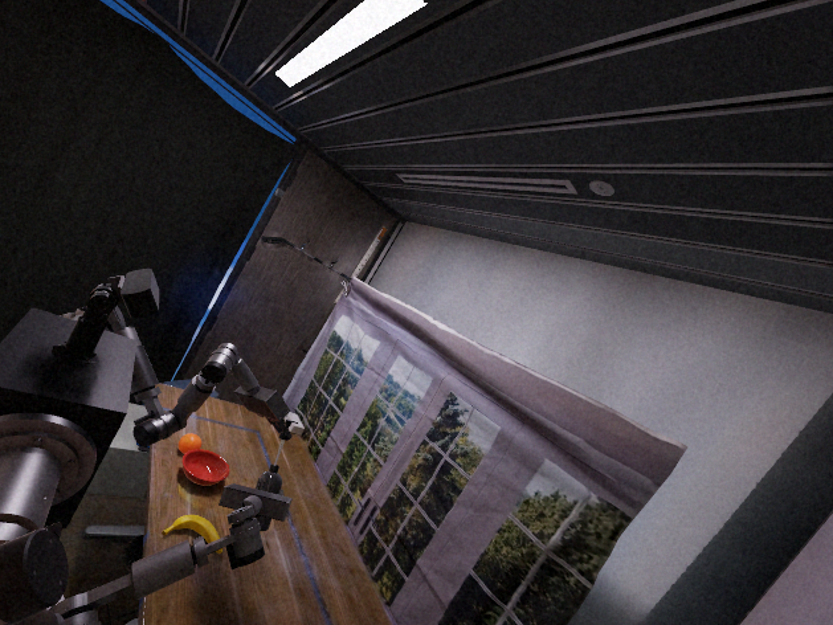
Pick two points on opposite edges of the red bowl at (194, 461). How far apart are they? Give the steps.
Physical span ≈ 16.0 cm
Edge pixels: (183, 467), (228, 467)
Apparent span = 228 - 183 = 45 px
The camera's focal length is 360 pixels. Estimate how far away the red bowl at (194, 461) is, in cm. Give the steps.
Depth = focal length × physical span / apparent span = 360 × 16.0 / 45 = 128.0 cm
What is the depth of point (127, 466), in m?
2.002
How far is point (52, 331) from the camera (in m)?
0.646
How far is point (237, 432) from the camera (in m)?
1.643
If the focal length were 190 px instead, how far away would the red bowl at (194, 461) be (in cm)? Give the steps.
Depth = focal length × physical span / apparent span = 190 × 16.0 / 45 = 67.6 cm
